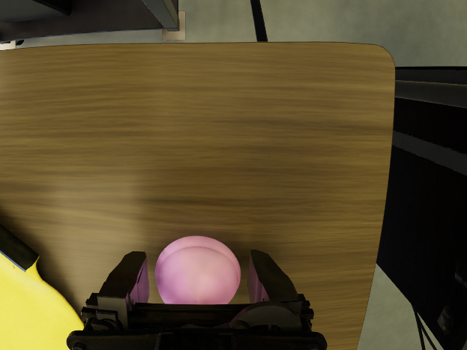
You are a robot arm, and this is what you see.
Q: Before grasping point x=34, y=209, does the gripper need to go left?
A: yes
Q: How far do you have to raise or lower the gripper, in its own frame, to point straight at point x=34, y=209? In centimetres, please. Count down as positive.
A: -2.9
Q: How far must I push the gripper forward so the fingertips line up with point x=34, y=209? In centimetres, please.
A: 0.8
